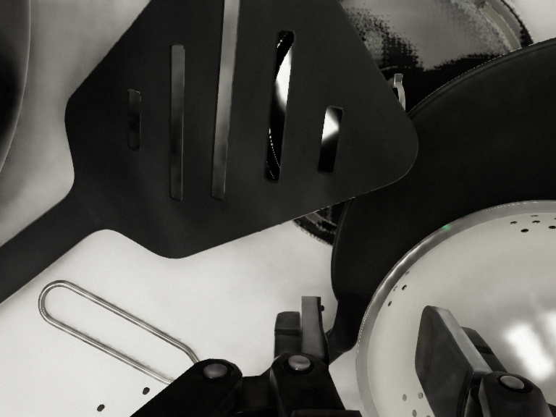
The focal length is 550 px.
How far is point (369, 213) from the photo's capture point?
179 mm

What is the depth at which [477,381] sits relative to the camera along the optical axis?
0.129 metres

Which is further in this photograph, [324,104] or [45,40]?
[45,40]

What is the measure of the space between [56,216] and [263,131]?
8.8 centimetres

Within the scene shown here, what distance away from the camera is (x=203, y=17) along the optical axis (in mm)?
149

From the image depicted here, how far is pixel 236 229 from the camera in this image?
0.587 ft

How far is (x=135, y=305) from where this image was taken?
8.21 inches

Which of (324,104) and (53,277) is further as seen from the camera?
(53,277)

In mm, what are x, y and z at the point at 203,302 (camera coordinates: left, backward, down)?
(28, -208, 35)

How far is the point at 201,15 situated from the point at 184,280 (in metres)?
0.099

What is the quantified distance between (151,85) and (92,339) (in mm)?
104

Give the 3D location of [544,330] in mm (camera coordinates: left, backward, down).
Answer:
(-93, -199, 43)

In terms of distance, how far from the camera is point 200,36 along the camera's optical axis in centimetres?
15.2

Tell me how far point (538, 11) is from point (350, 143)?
0.085 metres

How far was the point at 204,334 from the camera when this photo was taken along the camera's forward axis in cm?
21.1

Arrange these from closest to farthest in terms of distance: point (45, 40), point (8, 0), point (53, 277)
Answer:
point (8, 0)
point (45, 40)
point (53, 277)

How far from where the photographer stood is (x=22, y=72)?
0.156 m
